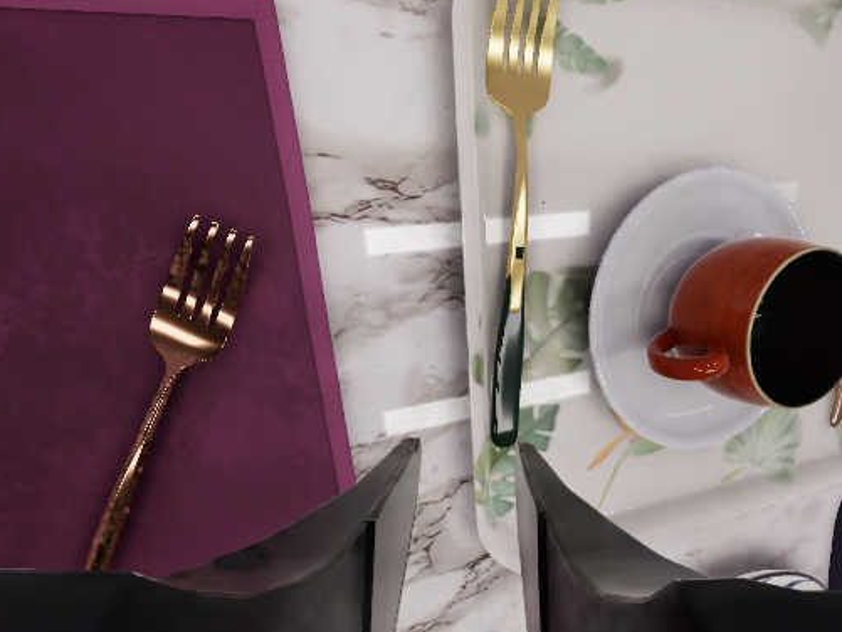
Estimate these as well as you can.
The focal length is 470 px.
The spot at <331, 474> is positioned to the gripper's left.
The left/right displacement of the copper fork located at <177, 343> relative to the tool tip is 0.117 metres left.
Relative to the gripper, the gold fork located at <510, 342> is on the right.
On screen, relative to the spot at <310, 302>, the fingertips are lower.
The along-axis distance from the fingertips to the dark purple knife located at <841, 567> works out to 0.064 metres.
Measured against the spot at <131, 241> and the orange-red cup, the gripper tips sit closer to the spot at <131, 241>.
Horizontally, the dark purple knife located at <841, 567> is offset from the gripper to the right.
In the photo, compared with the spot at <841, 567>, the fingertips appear higher.
